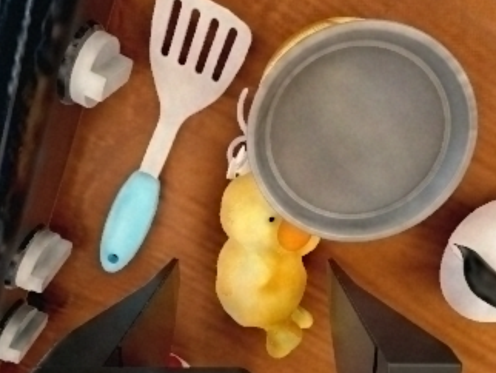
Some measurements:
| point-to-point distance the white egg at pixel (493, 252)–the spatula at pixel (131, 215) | 15 cm |
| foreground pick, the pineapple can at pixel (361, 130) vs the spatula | The pineapple can |
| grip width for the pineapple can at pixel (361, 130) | 6 cm |
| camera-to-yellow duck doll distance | 17 cm |
